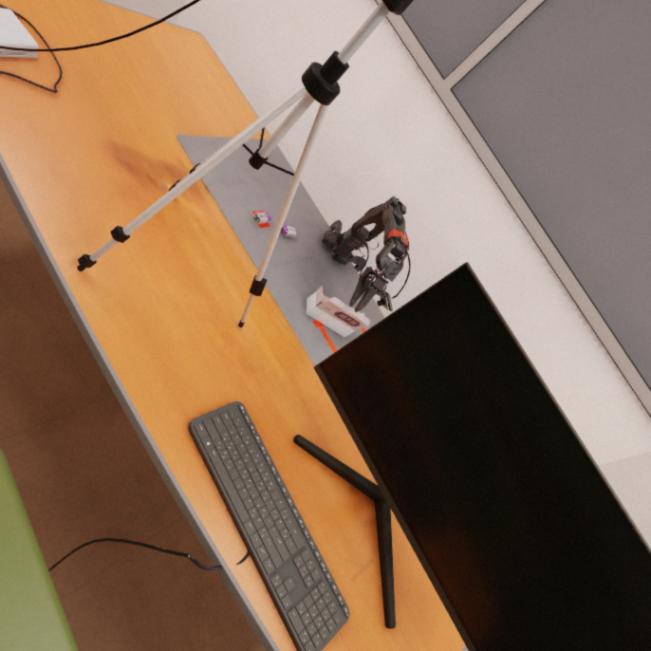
Tip to tip, the keyboard at pixel x=303, y=608 measures about 0.434 m.
